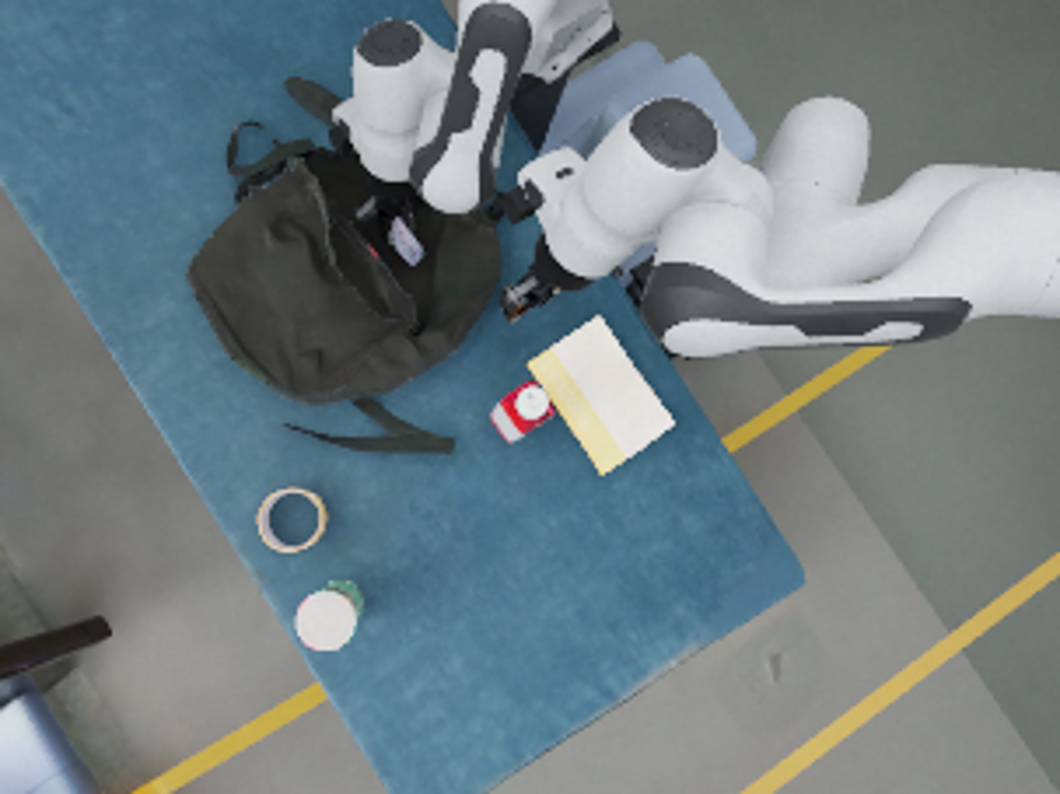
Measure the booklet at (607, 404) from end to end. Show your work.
True span ≈ 20.8 cm
Opposite edges: (564, 339), (639, 450)
Span in the image = sqrt((639 - 564)^2 + (450 - 339)^2) = 134 px
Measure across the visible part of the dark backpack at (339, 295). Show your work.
True span ≈ 40.2 cm
Opposite edges: (196, 254), (468, 333)
Span in the image = sqrt((468 - 196)^2 + (333 - 254)^2) = 283 px
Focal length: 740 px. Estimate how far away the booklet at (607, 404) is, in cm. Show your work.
Depth = focal length * true span / span in the image = 740 * 20.8 / 134 = 114.9 cm
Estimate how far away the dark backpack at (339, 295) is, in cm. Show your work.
Depth = focal length * true span / span in the image = 740 * 40.2 / 283 = 105.1 cm
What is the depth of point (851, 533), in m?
2.032
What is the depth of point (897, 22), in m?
2.189
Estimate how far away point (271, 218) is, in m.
1.072
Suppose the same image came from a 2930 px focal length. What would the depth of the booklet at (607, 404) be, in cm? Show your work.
Depth = focal length * true span / span in the image = 2930 * 20.8 / 134 = 454.8 cm
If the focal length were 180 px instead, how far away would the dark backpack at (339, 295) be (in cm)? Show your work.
Depth = focal length * true span / span in the image = 180 * 40.2 / 283 = 25.6 cm
